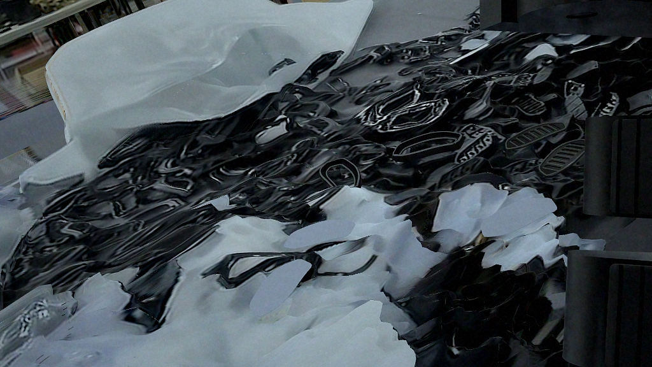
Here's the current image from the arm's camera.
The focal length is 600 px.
The z-distance from the camera to the spot at x=638, y=32 is 7.1 cm.
The spot at x=491, y=278 lies at roughly 36.9 cm from the camera.
Of the spot at x=297, y=281 and the spot at x=160, y=178, the shallower in depth is the spot at x=297, y=281.
